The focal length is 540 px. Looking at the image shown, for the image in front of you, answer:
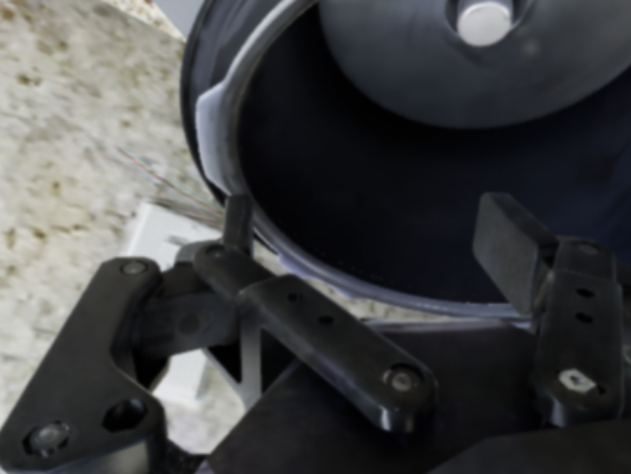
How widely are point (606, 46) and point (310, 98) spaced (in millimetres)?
146

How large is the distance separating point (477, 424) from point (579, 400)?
0.55 inches

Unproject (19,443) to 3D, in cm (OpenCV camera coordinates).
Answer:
(-4.1, 2.8, 7.0)

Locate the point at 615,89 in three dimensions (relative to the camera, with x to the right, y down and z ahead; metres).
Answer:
(0.160, -0.079, 0.307)

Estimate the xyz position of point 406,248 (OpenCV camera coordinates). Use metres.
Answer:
(0.049, 0.006, 0.301)

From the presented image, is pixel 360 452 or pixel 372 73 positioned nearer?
pixel 360 452

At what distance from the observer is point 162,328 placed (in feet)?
0.38

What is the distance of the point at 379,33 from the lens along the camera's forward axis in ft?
0.94

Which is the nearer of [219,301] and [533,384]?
[533,384]

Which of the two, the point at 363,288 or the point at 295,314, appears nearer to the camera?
the point at 295,314

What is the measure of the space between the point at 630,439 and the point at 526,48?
27.1 centimetres

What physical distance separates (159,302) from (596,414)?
82 mm

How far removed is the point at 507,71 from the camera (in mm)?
294

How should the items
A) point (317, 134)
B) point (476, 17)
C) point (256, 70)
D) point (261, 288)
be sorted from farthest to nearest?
point (317, 134)
point (476, 17)
point (256, 70)
point (261, 288)

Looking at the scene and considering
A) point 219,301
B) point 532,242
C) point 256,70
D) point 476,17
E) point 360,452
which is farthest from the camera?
point 476,17

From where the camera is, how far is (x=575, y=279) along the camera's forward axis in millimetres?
108

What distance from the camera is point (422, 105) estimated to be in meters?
0.32

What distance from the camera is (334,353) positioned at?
0.08 meters

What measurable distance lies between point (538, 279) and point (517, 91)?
19.3cm

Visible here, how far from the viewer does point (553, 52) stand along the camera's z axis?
28.1 centimetres

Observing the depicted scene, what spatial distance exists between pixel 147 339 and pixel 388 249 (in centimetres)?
19.8

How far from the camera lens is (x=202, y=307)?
0.12m

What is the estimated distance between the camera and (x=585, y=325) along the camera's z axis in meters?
0.10
